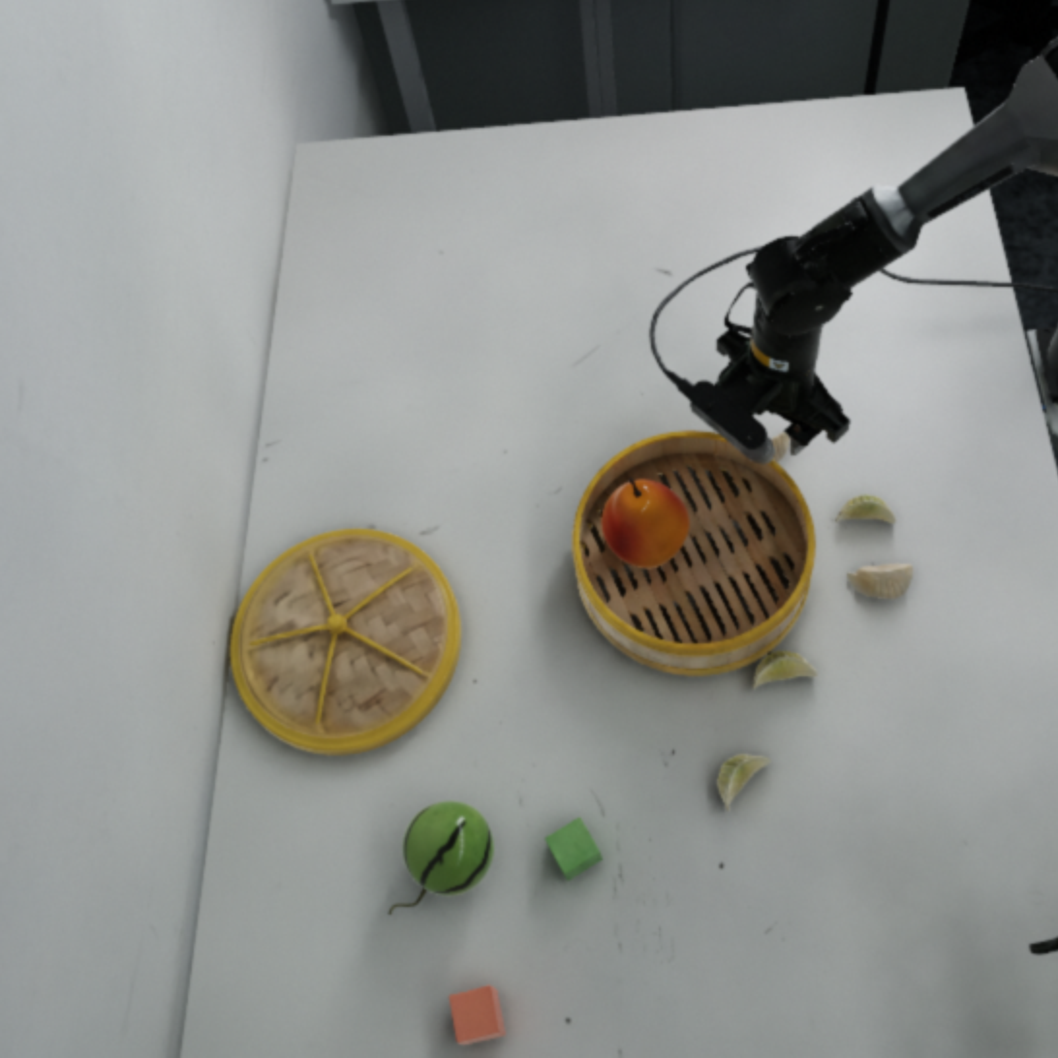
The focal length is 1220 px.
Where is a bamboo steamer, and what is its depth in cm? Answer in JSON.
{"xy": [723, 655], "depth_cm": 107.1}
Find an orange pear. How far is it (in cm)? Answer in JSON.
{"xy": [655, 510], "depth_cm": 107.7}
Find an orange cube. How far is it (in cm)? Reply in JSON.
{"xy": [469, 1006], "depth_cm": 96.3}
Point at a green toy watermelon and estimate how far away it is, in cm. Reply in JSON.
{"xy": [460, 845], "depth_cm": 98.8}
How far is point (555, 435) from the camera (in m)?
1.249
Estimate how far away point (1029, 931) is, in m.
0.972
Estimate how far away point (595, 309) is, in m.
1.320
